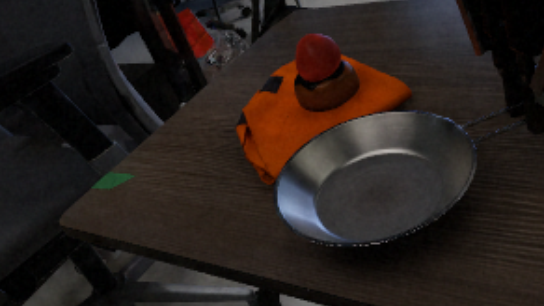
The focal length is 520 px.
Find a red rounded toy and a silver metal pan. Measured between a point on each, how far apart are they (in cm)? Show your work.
Red rounded toy: pixel (321, 62), depth ≈ 45.5 cm
Silver metal pan: pixel (423, 165), depth ≈ 36.6 cm
Difference across the image ≈ 10.7 cm
Depth difference = 45.5 - 36.6 = 8.9 cm
Distance = sqrt(difference across the image^2 + depth difference^2) = sqrt(10.7^2 + 8.9^2) = 13.9 cm
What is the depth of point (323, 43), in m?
0.46
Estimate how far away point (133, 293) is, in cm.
115.9
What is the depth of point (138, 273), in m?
1.24
